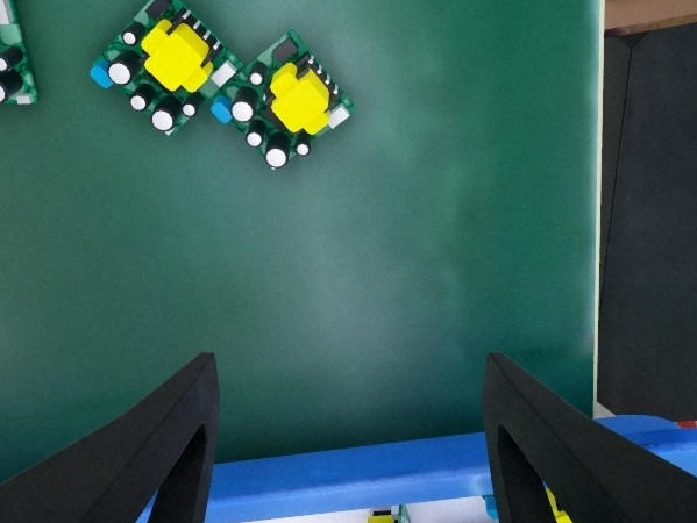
Is the point at (297, 481) less than 400 mm out from the lens?
A: No
B: Yes
=> B
which one closer to camera, the green circuit board at (286, 83) or the point at (638, 231)?
A: the point at (638, 231)
B: the green circuit board at (286, 83)
=> B
Tell me how much more distant the point at (674, 371) is than the point at (635, 156).
A: 101 mm
B: 163 mm
=> B
